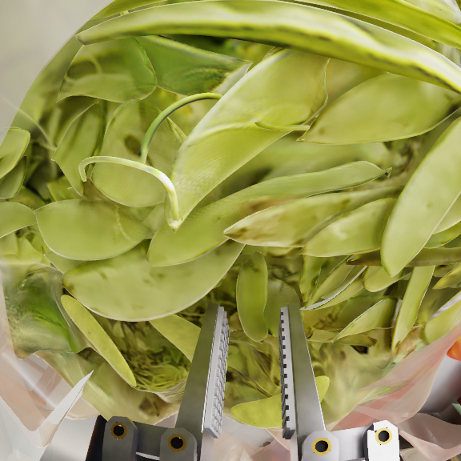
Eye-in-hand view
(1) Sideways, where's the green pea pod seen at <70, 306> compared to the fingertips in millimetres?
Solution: 136 to the left
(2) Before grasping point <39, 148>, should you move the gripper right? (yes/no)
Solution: No
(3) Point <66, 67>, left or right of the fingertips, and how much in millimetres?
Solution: 58 to the left
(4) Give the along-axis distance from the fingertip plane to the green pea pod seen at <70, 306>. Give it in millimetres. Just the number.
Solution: 22
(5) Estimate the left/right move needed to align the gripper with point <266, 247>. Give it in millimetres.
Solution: 6 to the right
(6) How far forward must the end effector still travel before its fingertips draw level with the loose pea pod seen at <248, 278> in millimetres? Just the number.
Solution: 6
